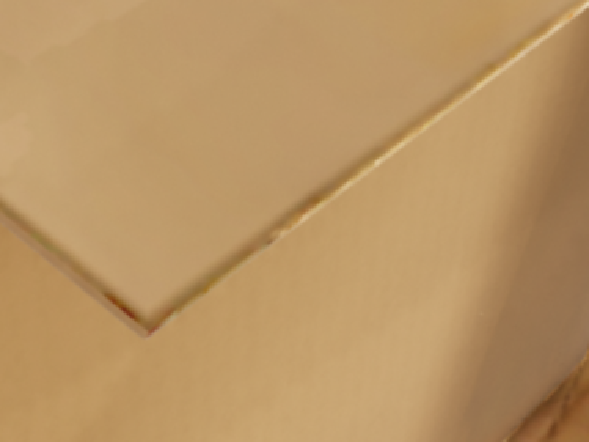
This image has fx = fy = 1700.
point [465, 132] depth value:
41.3 cm
point [371, 324] camera distance:
42.6 cm
point [376, 368] → point [357, 318] length:
3.1 cm
3D dist point [465, 132] to point [380, 221]:
3.3 cm
point [357, 318] depth from viewpoint:
41.7 cm
point [376, 368] observed depth:
44.4 cm
